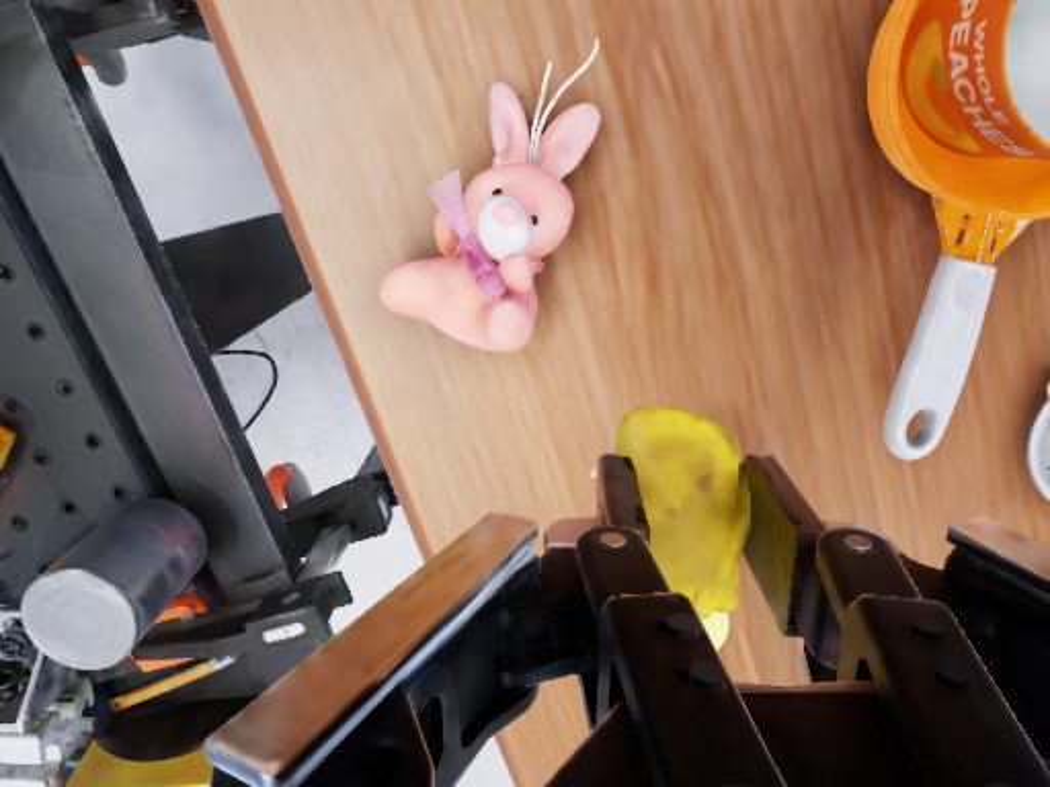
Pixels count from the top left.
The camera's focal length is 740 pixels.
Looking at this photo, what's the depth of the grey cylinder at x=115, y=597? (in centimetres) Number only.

27.2

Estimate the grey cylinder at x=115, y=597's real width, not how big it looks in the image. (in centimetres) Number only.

4.2

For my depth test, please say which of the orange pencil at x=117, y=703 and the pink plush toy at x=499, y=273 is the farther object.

orange pencil

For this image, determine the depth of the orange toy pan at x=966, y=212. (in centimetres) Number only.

22.5

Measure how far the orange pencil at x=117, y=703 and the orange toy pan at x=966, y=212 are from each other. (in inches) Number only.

16.6

